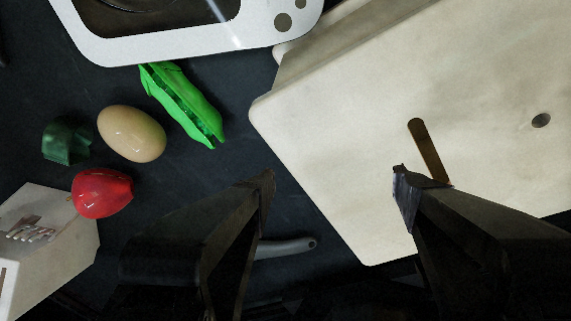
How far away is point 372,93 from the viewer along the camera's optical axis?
0.149 metres

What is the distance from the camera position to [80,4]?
21.5 cm

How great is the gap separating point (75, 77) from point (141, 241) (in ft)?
0.901

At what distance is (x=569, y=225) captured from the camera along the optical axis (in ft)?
1.093

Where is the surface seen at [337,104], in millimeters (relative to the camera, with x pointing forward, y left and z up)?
(155, -27, 28)

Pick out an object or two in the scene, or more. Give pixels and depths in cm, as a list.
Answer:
- red toy food (111, 189): 32.2 cm
- egg (122, 121): 27.1 cm
- green vegetable (167, 103): 26.6 cm

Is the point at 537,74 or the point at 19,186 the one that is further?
the point at 19,186

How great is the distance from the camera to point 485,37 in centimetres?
12.8

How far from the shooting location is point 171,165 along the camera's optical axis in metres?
0.341

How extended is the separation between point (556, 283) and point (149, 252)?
0.095 meters

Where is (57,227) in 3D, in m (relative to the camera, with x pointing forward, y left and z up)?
(0.343, 0.236, -0.070)

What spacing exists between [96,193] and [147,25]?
7.07 inches

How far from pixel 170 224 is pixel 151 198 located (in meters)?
0.313

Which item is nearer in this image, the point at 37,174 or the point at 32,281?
the point at 32,281

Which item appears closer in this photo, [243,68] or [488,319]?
[488,319]

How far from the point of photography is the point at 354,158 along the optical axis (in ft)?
0.570

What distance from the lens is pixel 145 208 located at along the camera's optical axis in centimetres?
38.8

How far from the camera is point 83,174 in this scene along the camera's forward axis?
12.57 inches
